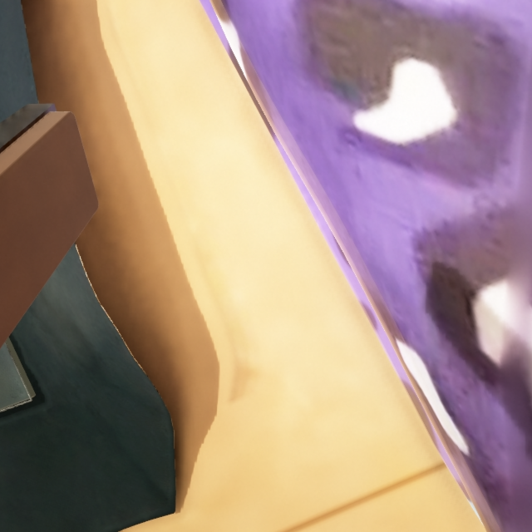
1. How far must you still advance to be level with pixel (21, 7)?
19.9 cm.
2. Please estimate how far pixel (444, 2) lies ahead of the gripper tips along its pointing axis.
8.6 cm.
3. What's the approach-axis offset to pixel (320, 25) from the fingertips?
8.6 cm.
4. What lateral offset separates pixel (444, 2) from the gripper's fingertips?
2.7 cm right.
5. Is pixel (320, 25) left or right of the gripper, and by how much?
0.5 cm left.
